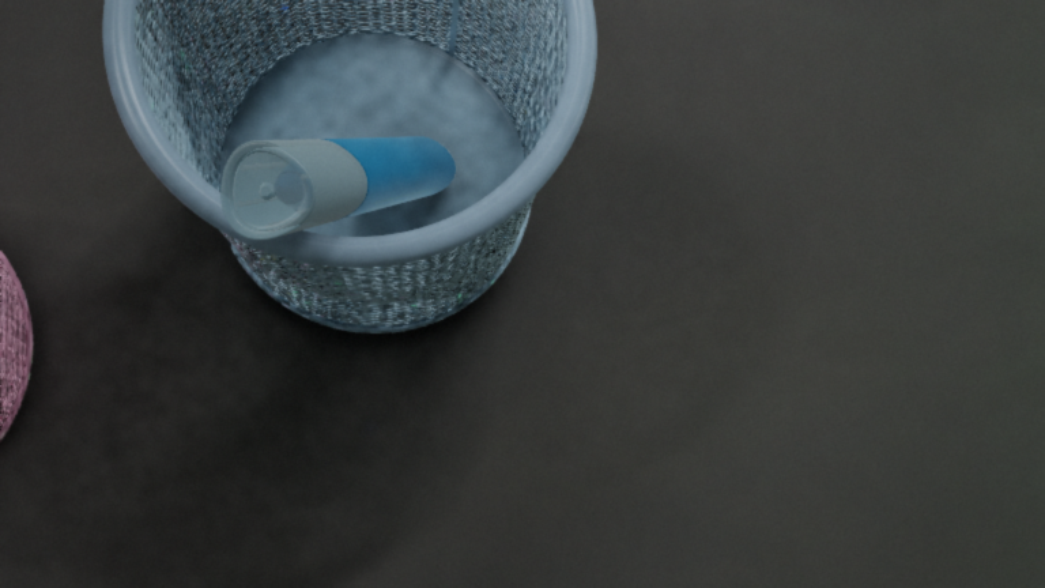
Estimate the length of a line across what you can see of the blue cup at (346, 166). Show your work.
True size ~ 7.3 cm
Edges: (148, 166), (557, 166)
Size in the image = 557 - 148 = 409 px
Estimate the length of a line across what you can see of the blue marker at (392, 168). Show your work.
True size ~ 1.4 cm
Edges: (384, 137), (401, 202)
Size in the image = sqrt((401 - 384)**2 + (202 - 137)**2) = 67 px
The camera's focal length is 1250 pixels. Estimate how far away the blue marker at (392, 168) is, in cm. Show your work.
Depth = focal length * true size / size in the image = 1250 * 1.4 / 67 = 26.1 cm
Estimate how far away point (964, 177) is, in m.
0.345
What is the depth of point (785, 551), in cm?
31.9
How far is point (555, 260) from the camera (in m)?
0.327
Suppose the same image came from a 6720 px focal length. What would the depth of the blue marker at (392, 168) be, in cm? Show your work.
Depth = focal length * true size / size in the image = 6720 * 1.4 / 67 = 140.4 cm
